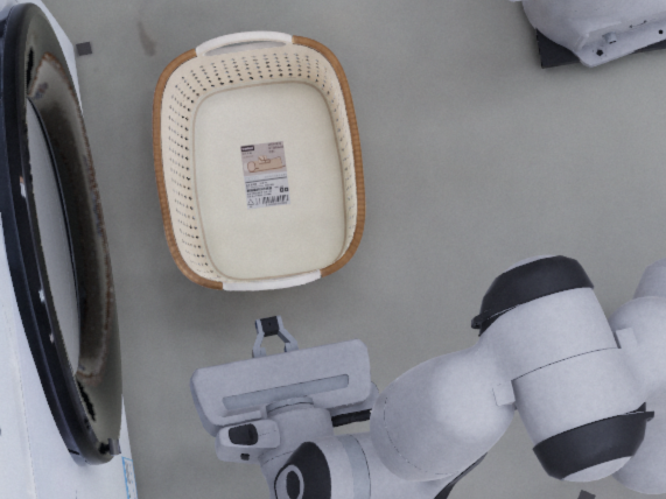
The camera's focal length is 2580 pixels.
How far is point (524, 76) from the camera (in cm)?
315.9
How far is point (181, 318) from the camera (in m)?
3.143
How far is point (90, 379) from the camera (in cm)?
273.5
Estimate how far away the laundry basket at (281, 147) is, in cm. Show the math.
Physical size ≈ 30.3 cm
Opposite edges: (243, 32), (272, 289)
Size in pixels = √((272 − 243)² + (289 − 32)²) = 259 px
Distance = focal length × physical size ÷ size in pixels = 2580 × 30.3 ÷ 259 = 301.8 cm
